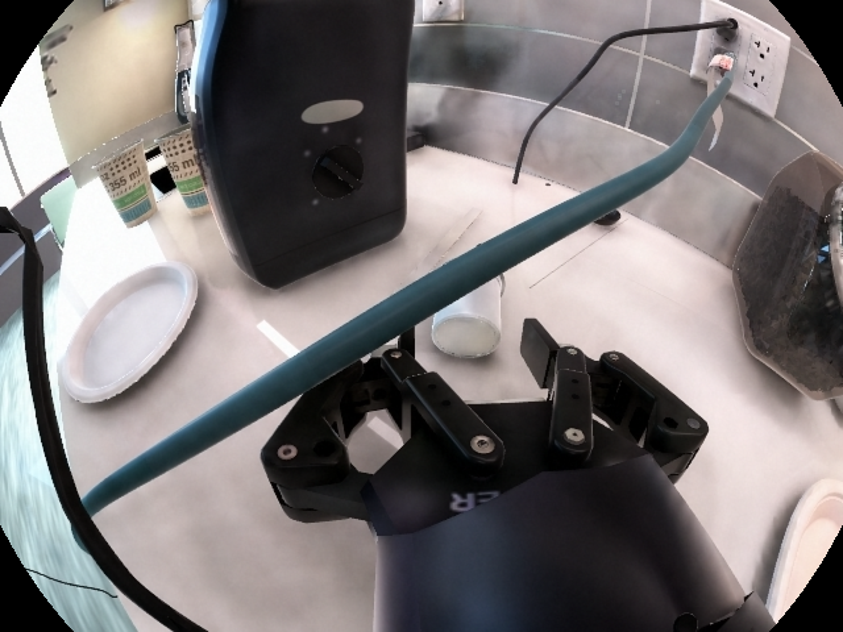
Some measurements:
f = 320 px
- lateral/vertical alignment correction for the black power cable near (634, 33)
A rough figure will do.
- 0.17 meters right, 0.25 meters up
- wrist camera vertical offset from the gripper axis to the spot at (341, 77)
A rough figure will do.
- 0.15 meters up
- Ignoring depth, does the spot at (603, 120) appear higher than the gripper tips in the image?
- yes
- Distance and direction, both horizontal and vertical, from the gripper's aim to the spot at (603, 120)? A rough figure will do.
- 0.21 meters right, 0.18 meters up
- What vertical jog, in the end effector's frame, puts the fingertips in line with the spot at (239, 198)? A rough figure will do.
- 0.08 meters up
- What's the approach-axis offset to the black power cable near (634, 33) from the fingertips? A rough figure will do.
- 0.10 meters
